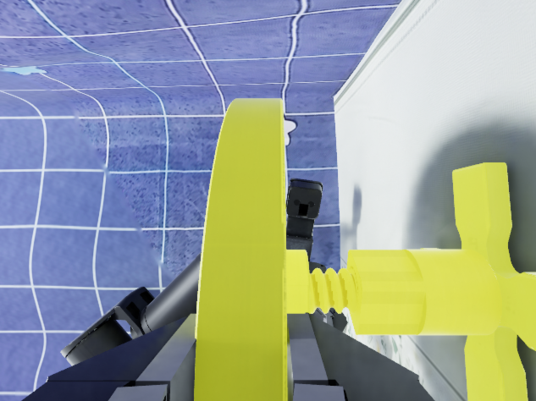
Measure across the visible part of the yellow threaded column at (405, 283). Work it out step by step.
Real size ≈ 4.1 cm
Opposite edges: (405, 249), (405, 335)
Size in pixels = 335 − 249 = 86 px
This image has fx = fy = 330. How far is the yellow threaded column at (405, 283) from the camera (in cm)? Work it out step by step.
Distance = focal length × real size / size in pixels = 330 × 4.1 / 86 = 15.7 cm
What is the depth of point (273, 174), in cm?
9.2
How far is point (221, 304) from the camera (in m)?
0.076
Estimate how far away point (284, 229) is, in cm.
8.3
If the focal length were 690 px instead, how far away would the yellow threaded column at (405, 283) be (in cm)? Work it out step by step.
Distance = focal length × real size / size in pixels = 690 × 4.1 / 86 = 32.9 cm
